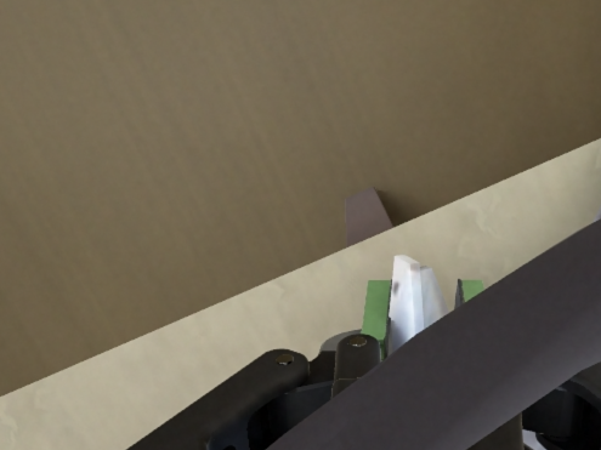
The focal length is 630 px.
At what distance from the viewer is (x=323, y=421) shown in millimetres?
68

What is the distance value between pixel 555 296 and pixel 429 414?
0.018 metres

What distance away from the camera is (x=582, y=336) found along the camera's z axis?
56mm

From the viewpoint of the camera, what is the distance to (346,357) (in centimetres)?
16.1

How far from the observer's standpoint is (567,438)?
153mm

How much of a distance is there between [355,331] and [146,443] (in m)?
0.068

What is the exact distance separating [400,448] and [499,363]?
0.013m

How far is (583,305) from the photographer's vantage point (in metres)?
0.058

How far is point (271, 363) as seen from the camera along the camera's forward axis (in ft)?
0.537

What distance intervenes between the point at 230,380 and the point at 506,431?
2.73 inches

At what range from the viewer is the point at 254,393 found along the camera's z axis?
0.501 feet

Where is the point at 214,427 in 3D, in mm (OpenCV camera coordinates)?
(-19, 45, 143)

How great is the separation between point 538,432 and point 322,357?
62 millimetres

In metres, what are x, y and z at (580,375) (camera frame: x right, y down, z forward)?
(0.068, 0.037, 0.142)

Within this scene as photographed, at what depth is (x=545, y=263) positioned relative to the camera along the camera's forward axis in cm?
6.7

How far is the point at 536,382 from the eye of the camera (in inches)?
2.19

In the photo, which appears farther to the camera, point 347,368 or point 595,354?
point 347,368

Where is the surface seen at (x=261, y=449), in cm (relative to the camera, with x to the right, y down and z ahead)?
(-1.0, 5.9, 16.7)

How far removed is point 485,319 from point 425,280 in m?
0.114
